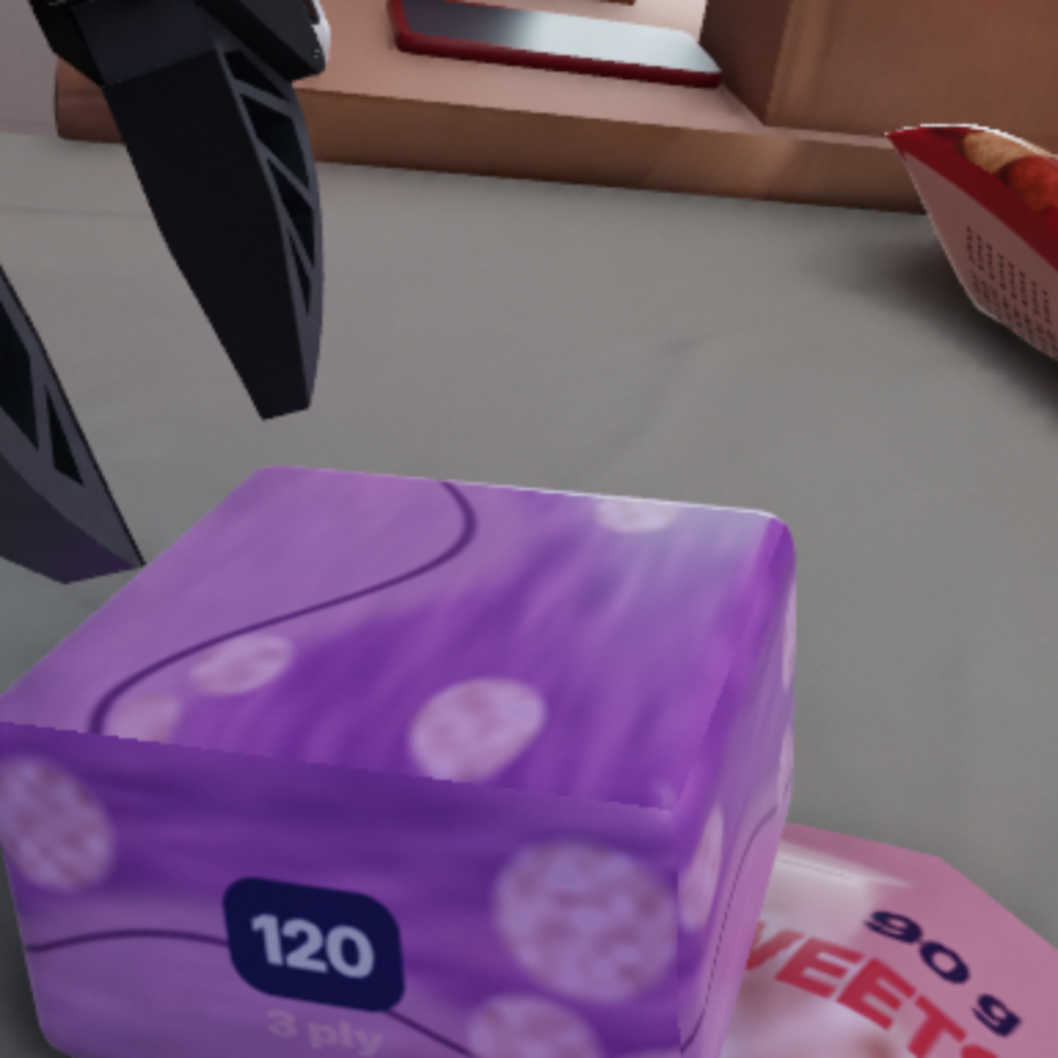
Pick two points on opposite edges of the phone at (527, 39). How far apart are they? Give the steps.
Actual span ≈ 16.3 cm
Endpoints: (388, 21), (715, 64)
Apparent span = √((715 - 388)² + (64 - 21)²) = 330 px
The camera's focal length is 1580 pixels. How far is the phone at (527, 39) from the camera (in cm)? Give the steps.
Depth = focal length × actual span / apparent span = 1580 × 16.3 / 330 = 78.0 cm
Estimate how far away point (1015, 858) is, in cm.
36.8
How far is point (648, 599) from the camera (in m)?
0.27
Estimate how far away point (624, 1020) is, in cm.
23.6
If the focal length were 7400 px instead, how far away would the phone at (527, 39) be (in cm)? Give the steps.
Depth = focal length × actual span / apparent span = 7400 × 16.3 / 330 = 365.5 cm
